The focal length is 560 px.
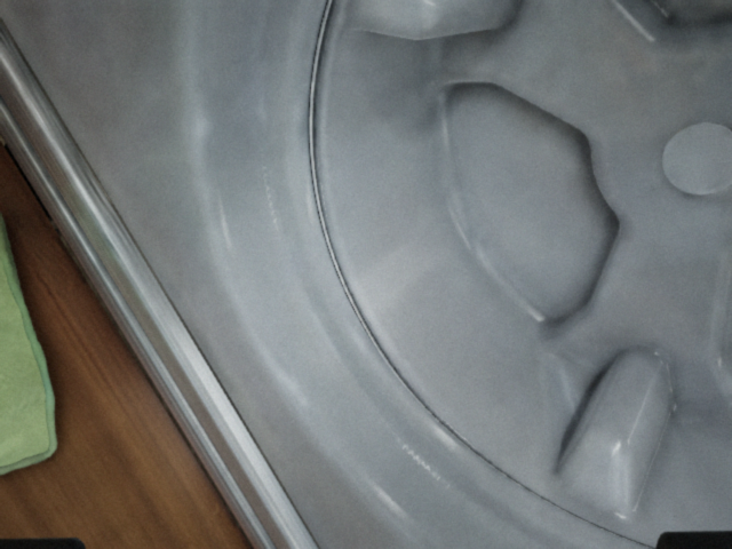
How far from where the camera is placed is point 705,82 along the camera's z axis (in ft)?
0.602

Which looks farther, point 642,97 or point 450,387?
point 450,387

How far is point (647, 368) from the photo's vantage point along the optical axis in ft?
0.739

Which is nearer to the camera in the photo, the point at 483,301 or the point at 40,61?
the point at 40,61

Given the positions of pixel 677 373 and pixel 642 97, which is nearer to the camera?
pixel 642 97

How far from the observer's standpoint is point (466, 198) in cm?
27.3

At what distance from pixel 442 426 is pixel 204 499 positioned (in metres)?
0.124

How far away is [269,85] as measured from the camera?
187mm

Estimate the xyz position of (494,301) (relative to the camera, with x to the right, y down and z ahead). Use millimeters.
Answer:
(63, 13, 271)

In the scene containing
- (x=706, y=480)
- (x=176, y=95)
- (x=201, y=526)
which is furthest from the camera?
(x=201, y=526)

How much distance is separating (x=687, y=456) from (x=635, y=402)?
0.101 feet

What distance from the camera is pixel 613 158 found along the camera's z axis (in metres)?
0.210

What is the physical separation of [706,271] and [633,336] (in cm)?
4.2

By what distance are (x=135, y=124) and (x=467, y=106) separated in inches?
5.57

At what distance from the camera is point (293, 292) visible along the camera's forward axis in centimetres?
22.1

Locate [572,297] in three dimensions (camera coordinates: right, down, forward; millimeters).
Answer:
(97, 11, 263)

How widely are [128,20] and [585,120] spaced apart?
163 millimetres

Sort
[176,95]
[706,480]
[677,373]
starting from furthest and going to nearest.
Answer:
[677,373] > [706,480] > [176,95]

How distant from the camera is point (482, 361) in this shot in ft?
0.811

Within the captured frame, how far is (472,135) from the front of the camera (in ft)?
0.846

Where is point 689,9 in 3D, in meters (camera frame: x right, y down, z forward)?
(0.111, -0.091, 0.191)

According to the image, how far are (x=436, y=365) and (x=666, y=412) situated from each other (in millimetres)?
97

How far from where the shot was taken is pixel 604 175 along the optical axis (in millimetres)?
215
